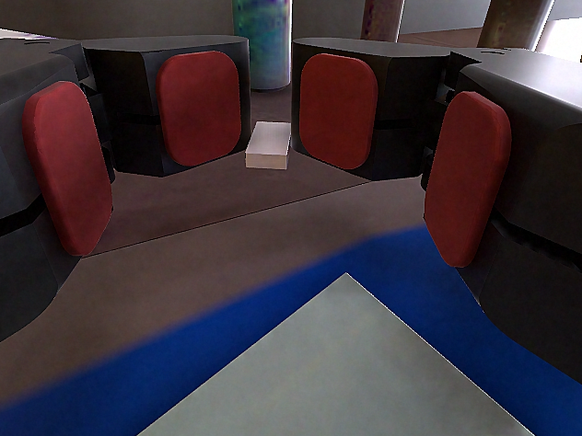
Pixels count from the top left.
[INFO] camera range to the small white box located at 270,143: 0.138 metres
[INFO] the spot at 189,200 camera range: 0.178 metres
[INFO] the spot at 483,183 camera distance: 0.066 metres
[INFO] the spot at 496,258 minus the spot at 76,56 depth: -0.033 metres
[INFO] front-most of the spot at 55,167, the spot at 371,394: the spot at 55,167
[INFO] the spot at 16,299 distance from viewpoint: 0.066 metres
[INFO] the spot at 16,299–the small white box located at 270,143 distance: 0.093 metres
